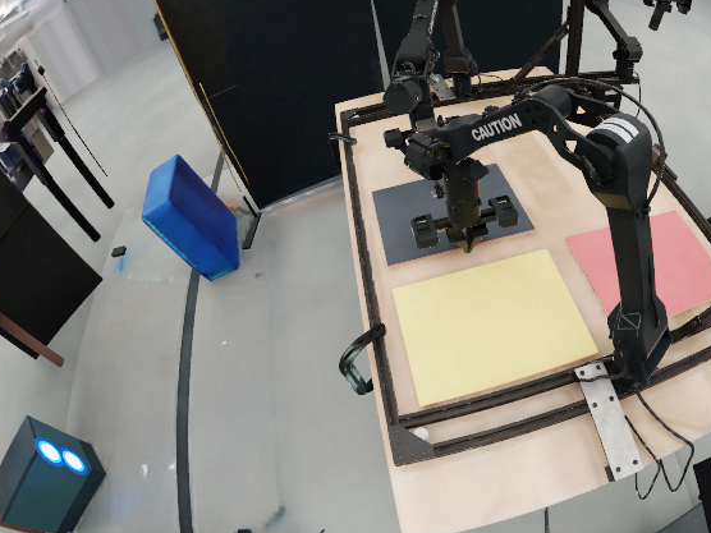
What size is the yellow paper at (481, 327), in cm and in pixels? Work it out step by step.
Physical span ~ 30.2 cm
Edge pixels: (406, 347), (574, 303)
Span in pixels = sqrt((574 - 406)**2 + (347 - 303)**2) = 174 px
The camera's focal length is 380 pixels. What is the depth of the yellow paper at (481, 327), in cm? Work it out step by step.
Distance = focal length * physical span / span in pixels = 380 * 30.2 / 174 = 66.0 cm
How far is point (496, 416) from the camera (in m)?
0.548
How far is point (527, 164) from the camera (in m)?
0.867
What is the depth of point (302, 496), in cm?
121.2
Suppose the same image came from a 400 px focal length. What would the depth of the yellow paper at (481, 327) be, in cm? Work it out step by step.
Distance = focal length * physical span / span in pixels = 400 * 30.2 / 174 = 69.4 cm
